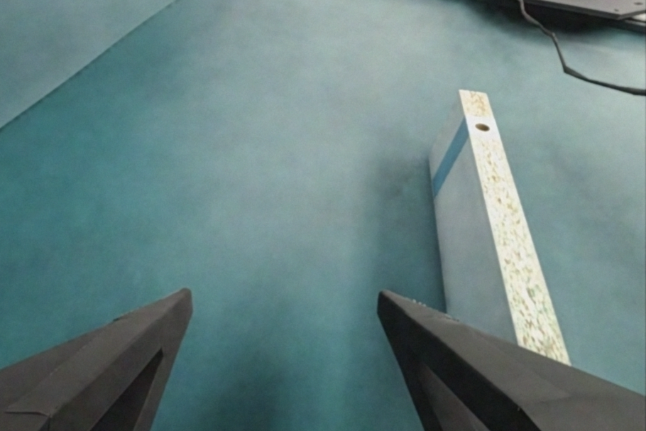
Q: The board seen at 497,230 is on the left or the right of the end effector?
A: right
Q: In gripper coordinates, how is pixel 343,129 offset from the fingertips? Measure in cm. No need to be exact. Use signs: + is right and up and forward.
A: 4, 2, 17
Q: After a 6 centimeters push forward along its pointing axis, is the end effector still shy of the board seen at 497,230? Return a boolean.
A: false
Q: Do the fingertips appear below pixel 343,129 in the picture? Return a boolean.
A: true
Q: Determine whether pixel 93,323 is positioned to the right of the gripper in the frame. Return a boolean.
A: false
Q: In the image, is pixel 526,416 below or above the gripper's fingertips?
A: below
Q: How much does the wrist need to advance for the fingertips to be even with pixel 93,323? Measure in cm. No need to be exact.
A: 3
